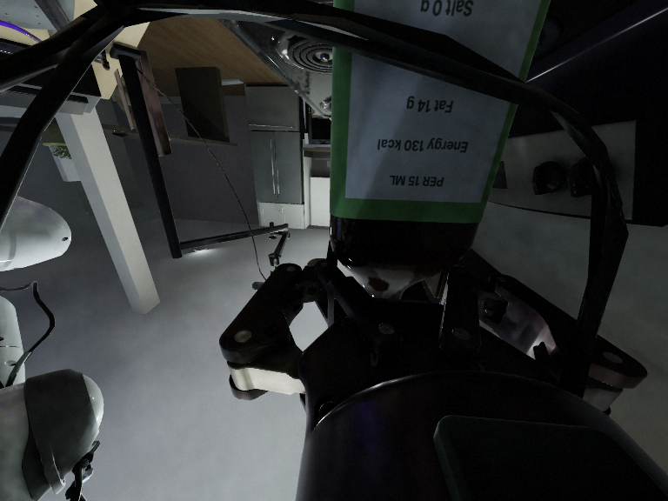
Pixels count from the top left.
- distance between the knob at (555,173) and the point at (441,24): 0.466 m.
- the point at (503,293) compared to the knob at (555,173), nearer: The point at (503,293).
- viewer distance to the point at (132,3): 0.065 m.
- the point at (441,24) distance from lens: 0.069 m.
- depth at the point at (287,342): 0.079 m.
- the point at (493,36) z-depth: 0.070 m.
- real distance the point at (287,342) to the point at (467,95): 0.110 m.
